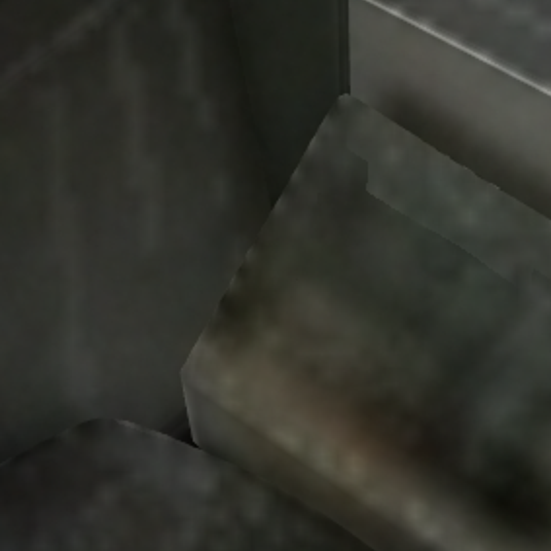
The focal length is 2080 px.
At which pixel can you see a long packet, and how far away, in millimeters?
(390, 285), 242 millimeters

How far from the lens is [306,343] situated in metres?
0.25

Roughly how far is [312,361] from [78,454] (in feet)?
0.12

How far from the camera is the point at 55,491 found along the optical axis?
25.8 centimetres

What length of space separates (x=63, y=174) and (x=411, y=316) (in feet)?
0.16

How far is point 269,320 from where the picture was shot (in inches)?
9.81

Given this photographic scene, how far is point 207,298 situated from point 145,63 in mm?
41

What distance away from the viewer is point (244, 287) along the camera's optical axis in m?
0.25

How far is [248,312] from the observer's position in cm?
25.1

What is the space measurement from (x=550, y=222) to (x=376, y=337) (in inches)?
0.97

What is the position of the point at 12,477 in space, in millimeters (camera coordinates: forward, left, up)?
(257, 32, -25)

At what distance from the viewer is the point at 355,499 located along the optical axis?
24.6 centimetres

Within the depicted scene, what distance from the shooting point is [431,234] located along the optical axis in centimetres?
23.9

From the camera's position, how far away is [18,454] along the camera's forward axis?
26.1cm

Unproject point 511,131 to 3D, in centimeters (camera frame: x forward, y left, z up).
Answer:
(24.7, -2.8, 1.7)
